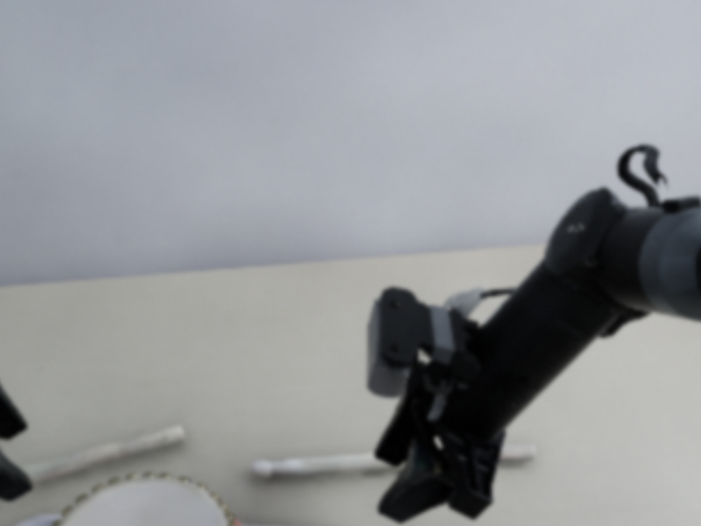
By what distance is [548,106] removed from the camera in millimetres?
953

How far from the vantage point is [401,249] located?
40.41 inches

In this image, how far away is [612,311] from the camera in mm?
601

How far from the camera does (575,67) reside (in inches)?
36.73

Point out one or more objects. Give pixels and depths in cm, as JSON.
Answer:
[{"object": "drumstick", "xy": [325, 469], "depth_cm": 78.6}]

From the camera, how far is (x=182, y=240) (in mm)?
976

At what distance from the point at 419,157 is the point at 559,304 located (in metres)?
0.39

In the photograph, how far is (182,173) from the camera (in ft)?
3.06

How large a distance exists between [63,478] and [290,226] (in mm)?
337

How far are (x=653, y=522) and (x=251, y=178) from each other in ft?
1.51

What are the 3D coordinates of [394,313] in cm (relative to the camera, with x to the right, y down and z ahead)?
(2.7, 3.2, 63.8)

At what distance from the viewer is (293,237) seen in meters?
1.00

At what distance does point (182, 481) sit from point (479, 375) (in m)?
0.21

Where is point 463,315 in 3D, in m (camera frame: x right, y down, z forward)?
(0.073, 0.035, 0.659)

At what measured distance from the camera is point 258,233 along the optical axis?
0.99 meters
